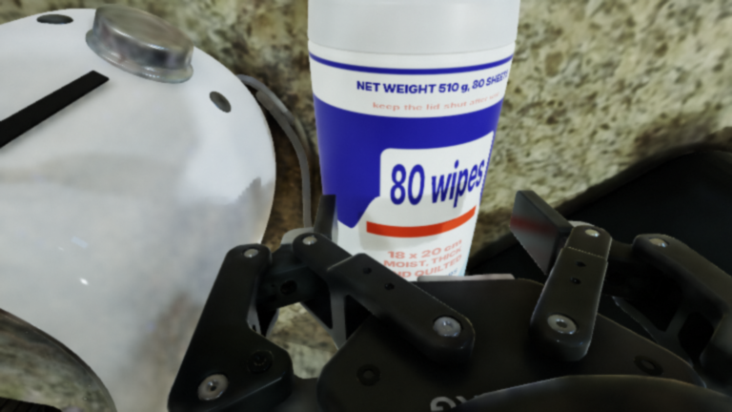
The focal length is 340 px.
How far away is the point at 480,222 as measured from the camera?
0.326m

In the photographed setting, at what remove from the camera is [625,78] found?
0.825 ft

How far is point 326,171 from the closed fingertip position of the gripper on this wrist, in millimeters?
60

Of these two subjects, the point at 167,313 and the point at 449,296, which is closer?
the point at 449,296

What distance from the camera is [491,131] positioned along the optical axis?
177mm

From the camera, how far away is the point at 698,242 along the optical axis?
23.6 cm

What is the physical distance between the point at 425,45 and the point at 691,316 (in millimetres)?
124

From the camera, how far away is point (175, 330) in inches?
5.18

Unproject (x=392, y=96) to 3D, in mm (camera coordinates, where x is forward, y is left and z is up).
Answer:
(149, -11, 47)

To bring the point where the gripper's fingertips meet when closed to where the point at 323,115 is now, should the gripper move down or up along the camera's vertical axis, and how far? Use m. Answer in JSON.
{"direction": "up", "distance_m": 0.044}

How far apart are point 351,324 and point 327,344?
36.3cm

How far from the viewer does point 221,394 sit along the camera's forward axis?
67 mm

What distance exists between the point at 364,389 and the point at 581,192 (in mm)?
312

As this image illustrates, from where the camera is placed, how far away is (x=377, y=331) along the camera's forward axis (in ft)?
0.276

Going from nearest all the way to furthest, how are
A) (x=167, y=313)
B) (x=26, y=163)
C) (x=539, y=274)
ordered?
(x=26, y=163)
(x=167, y=313)
(x=539, y=274)

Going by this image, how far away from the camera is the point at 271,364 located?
72mm

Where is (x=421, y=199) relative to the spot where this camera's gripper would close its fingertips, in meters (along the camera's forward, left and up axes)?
(0.004, -0.001, 0.000)

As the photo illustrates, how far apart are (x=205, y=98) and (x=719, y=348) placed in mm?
212

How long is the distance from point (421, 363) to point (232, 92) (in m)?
0.185

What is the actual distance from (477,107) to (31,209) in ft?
0.550

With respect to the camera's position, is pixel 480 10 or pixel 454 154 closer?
pixel 480 10

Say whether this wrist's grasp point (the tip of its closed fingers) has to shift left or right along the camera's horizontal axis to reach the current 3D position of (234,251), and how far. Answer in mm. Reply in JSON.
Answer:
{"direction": "left", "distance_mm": 71}

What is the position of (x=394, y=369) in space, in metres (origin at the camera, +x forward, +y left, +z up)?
(0.074, -0.006, -0.035)

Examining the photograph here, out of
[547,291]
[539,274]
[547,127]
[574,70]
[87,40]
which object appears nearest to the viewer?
[547,291]

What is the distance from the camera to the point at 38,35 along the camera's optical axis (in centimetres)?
14.8

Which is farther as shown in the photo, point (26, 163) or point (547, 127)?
point (547, 127)

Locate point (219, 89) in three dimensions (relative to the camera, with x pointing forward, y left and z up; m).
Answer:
(0.193, 0.082, 0.066)
